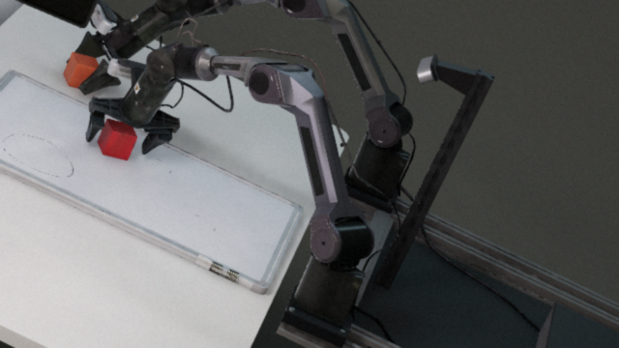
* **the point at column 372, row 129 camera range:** 4.24 metres
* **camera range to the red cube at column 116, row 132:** 4.06 metres
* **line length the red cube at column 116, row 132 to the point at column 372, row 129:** 0.49 metres
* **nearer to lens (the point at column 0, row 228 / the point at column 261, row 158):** The point at column 0, row 228
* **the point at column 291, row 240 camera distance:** 4.14 metres
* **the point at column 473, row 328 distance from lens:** 4.05 metres
